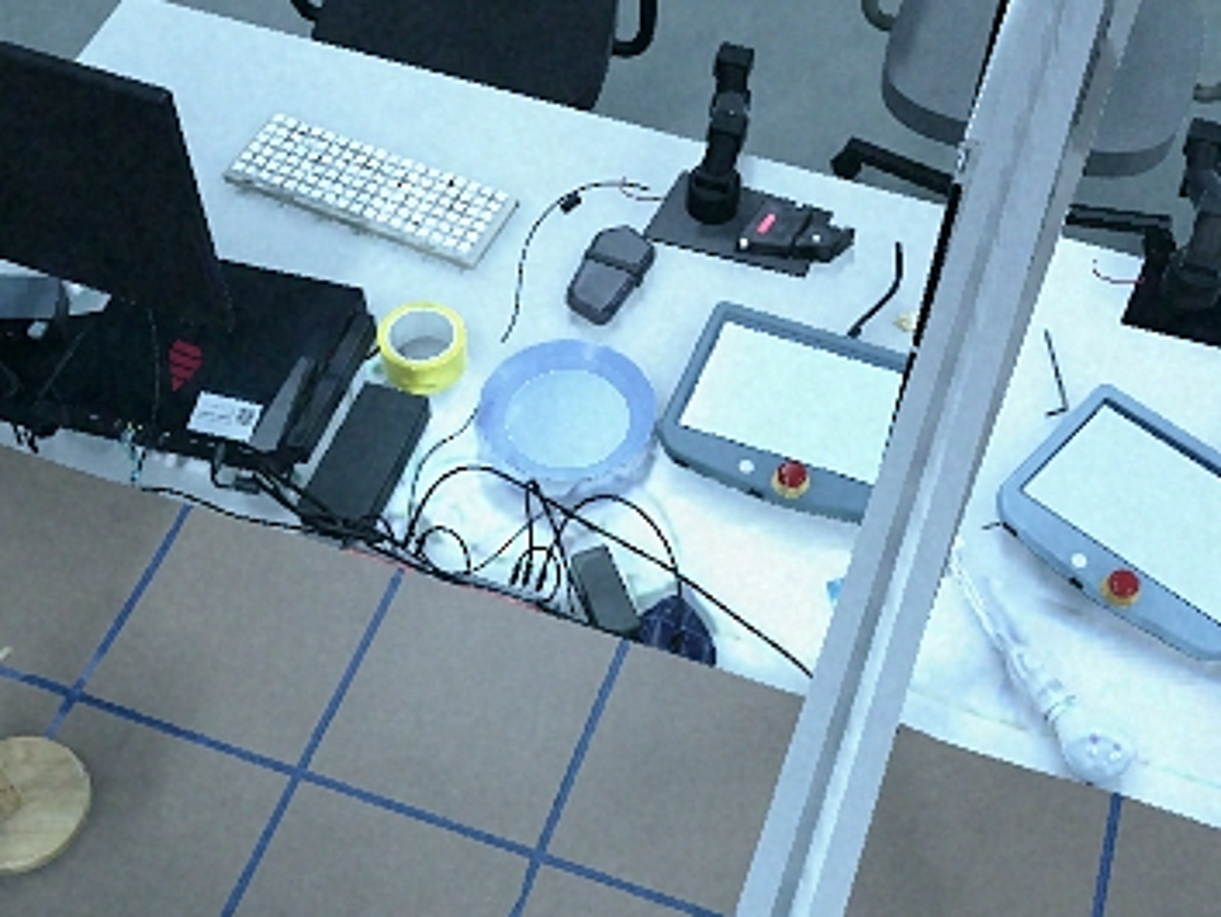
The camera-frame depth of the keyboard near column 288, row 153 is 2.06 meters.
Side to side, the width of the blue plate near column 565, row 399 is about 0.20 meters.
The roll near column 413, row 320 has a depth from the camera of 1.89 meters.
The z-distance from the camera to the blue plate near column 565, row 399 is 1.86 meters.
